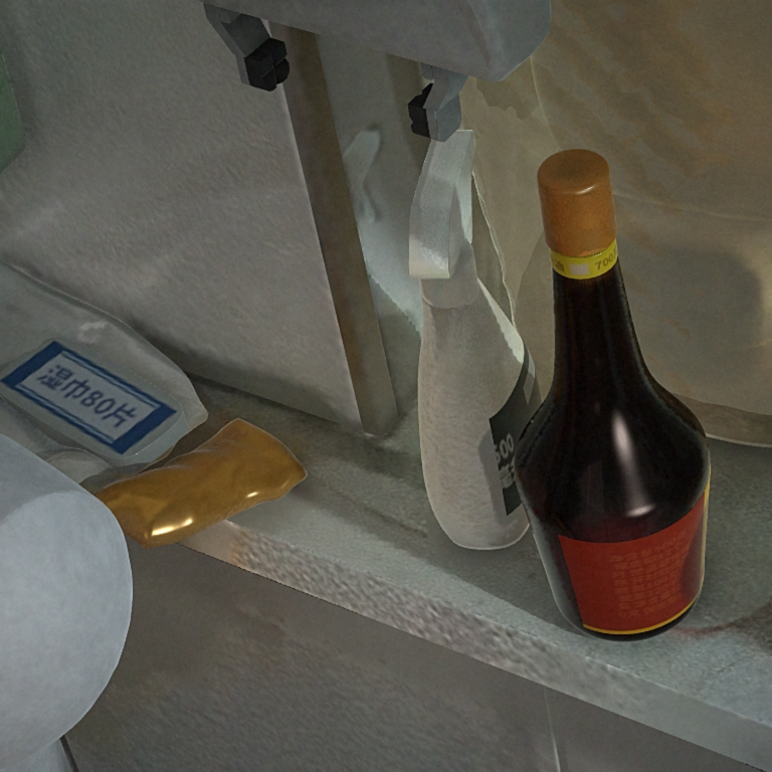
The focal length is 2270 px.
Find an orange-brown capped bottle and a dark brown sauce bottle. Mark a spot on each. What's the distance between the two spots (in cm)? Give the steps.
Orange-brown capped bottle: pixel (574, 234), depth ≈ 99.8 cm
Dark brown sauce bottle: pixel (581, 475), depth ≈ 107.2 cm
Offset across the image ≈ 10.9 cm
Depth offset = 107.2 - 99.8 = 7.4 cm
Straight-line distance = sqrt(offset across the image^2 + depth offset^2) = sqrt(10.9^2 + 7.4^2) = 13.2 cm
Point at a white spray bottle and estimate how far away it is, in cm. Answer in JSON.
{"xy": [462, 488], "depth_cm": 117.4}
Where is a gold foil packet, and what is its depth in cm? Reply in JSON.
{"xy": [168, 501], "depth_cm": 119.7}
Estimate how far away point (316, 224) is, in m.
1.192
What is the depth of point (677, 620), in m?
1.145
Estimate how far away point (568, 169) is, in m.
0.993
